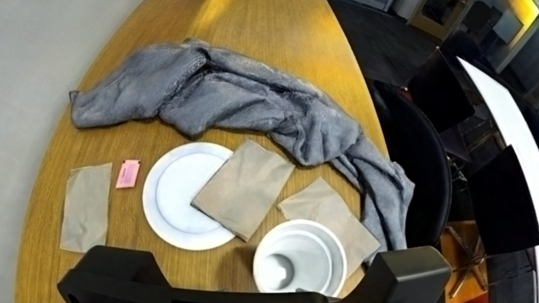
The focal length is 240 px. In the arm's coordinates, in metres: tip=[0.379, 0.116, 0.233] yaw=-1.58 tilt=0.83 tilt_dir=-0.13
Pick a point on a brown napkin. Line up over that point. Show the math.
Brown napkin: pixel (259, 186)
Where the gripper would land: (245, 286)
Offset right in the picture ≈ 0.021 m
Offset up in the picture ≈ 0.159 m
Picture right, in the arm's axes = (cos(yaw), sin(yaw)) = (cos(-1.58), sin(-1.58)) = (-0.009, -1.000)
Picture up, in the arm's axes = (-sin(yaw), cos(yaw)) = (1.000, -0.009)
Move = offset right * picture right + offset up * picture up = 0.021 * (-0.009, -1.000) + 0.159 * (1.000, -0.009) = (0.159, -0.022) m
Target = tip + move = (0.379, 0.116) + (0.159, -0.022) = (0.538, 0.094) m
Length of the move = sqrt(0.159^2 + (-0.022)^2) = 0.161 m
Lined up before moving (within 0.02 m)? 0.161 >= 0.02, so no
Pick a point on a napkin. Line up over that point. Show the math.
Napkin: pixel (79, 203)
Where the gripper would land: (245, 286)
Offset right in the picture ≈ -0.301 m
Offset up in the picture ≈ 0.109 m
Picture right, in the arm's axes = (cos(yaw), sin(yaw)) = (cos(-1.58), sin(-1.58)) = (-0.009, -1.000)
Picture up, in the arm's axes = (-sin(yaw), cos(yaw)) = (1.000, -0.009)
Move = offset right * picture right + offset up * picture up = -0.301 * (-0.009, -1.000) + 0.109 * (1.000, -0.009) = (0.112, 0.300) m
Target = tip + move = (0.379, 0.116) + (0.112, 0.300) = (0.491, 0.416) m
Length of the move = sqrt(0.112^2 + 0.300^2) = 0.320 m
Lined up before moving (within 0.02 m)? 0.320 >= 0.02, so no
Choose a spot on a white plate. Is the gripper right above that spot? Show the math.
White plate: pixel (204, 158)
Where the gripper would land: (245, 286)
Offset right in the picture ≈ -0.074 m
Offset up in the picture ≈ 0.202 m
Picture right, in the arm's axes = (cos(yaw), sin(yaw)) = (cos(-1.58), sin(-1.58)) = (-0.009, -1.000)
Picture up, in the arm's axes = (-sin(yaw), cos(yaw)) = (1.000, -0.009)
Move = offset right * picture right + offset up * picture up = -0.074 * (-0.009, -1.000) + 0.202 * (1.000, -0.009) = (0.203, 0.072) m
Target = tip + move = (0.379, 0.116) + (0.203, 0.072) = (0.582, 0.188) m
Length of the move = sqrt(0.203^2 + 0.072^2) = 0.215 m
Lined up (within 0.02 m)? 0.215 >= 0.02, so no
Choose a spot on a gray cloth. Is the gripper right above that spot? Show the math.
Gray cloth: pixel (238, 105)
Where the gripper would land: (245, 286)
Offset right in the picture ≈ -0.022 m
Offset up in the picture ≈ 0.293 m
Picture right, in the arm's axes = (cos(yaw), sin(yaw)) = (cos(-1.58), sin(-1.58)) = (-0.009, -1.000)
Picture up, in the arm's axes = (-sin(yaw), cos(yaw)) = (1.000, -0.009)
Move = offset right * picture right + offset up * picture up = -0.022 * (-0.009, -1.000) + 0.293 * (1.000, -0.009) = (0.293, 0.019) m
Target = tip + move = (0.379, 0.116) + (0.293, 0.019) = (0.672, 0.135) m
Length of the move = sqrt(0.293^2 + 0.019^2) = 0.294 m
Lined up (within 0.02 m)? 0.294 >= 0.02, so no
